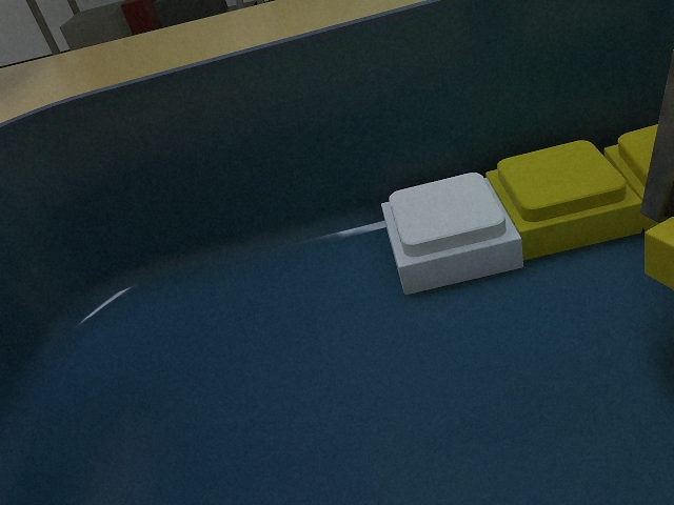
1. What's the depth to the white brick at <429, 254>? Reply in plain English.
The z-distance from the camera to the white brick at <429, 254> is 0.159 m.
2. I wonder if the spot at <258, 249> is further away from the camera than the yellow brick at <538, 195>.
yes
3. what depth is the spot at <516, 91> at
Reply in plain English.
The distance from the camera to the spot at <516, 91> is 0.181 m.
4. Which of the spot at <54, 74> or the spot at <21, 383> is the shorter distance from the camera? Reply in plain English.
Between the spot at <54, 74> and the spot at <21, 383>, the lens is nearest to the spot at <21, 383>.
5. Can you tell how far the spot at <463, 103> is from the camera? Reply in plain English.
Looking through the camera, the spot at <463, 103> is about 0.182 m away.
6. Order the spot at <396, 0> and the spot at <440, 270> by distance to the camera: which is closest? Reply in plain English.
Measured from the camera, the closer of the spot at <396, 0> and the spot at <440, 270> is the spot at <440, 270>.
